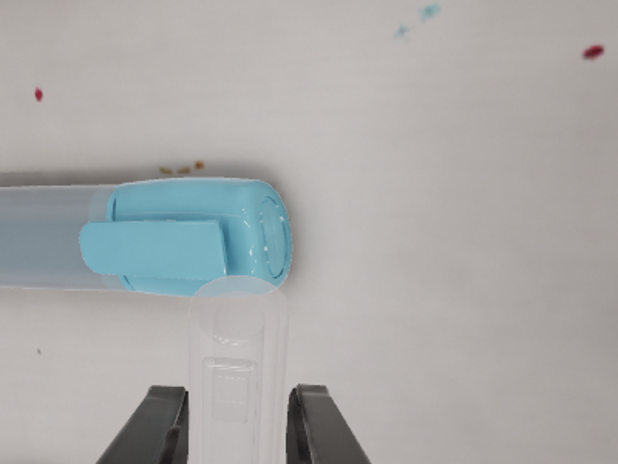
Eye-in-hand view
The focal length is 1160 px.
The range from the camera to the light blue pen cap at (218, 225) is 23.1 cm.
Of point (555, 277) and point (240, 130), the camera is farther from point (240, 130).
The distance from the camera to point (227, 58) is 24.1 cm.
Point (405, 75) is at a depth of 21.9 cm.
The actual distance between point (555, 277) and the light blue pen cap at (218, 225) is close to 6.6 cm.
